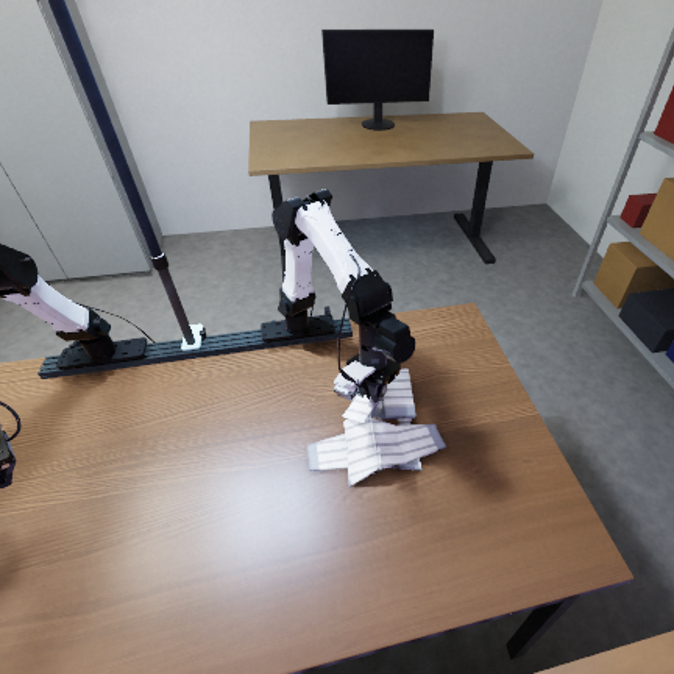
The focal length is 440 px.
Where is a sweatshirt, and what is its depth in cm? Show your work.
Pixel: (378, 432)
Edge pixels: (310, 471), (411, 420)
Size in the image = √((411 - 310)² + (471 - 420)²) = 113 px
Actual size ≈ 25.7 cm
Depth = focal length × actual size / size in the image = 440 × 25.7 / 113 = 100.1 cm
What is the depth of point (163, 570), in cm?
79.0
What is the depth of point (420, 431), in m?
1.012
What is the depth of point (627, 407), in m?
2.033
